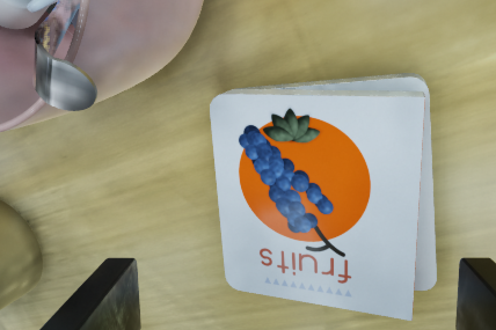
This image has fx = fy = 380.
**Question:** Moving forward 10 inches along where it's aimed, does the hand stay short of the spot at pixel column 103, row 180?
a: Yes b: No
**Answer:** b

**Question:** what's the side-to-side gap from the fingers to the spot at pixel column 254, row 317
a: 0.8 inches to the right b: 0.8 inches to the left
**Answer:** b

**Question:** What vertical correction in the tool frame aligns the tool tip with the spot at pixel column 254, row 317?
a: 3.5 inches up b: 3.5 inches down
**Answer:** b

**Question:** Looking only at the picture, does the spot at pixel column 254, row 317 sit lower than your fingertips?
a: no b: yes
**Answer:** b

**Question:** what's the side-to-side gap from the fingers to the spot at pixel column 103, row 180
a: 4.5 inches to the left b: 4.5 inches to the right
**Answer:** a

